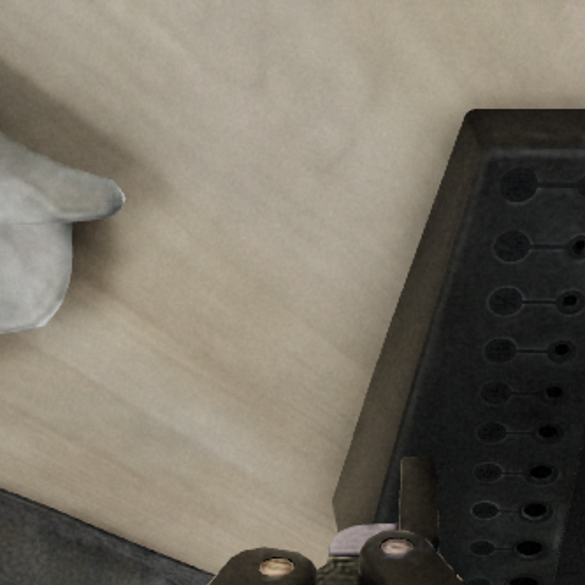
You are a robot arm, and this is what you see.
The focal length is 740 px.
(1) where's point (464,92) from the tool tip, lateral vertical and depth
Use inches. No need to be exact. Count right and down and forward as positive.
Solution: -1, -3, +1
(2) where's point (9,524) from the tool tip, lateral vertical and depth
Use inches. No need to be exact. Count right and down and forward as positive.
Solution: -8, +3, +6
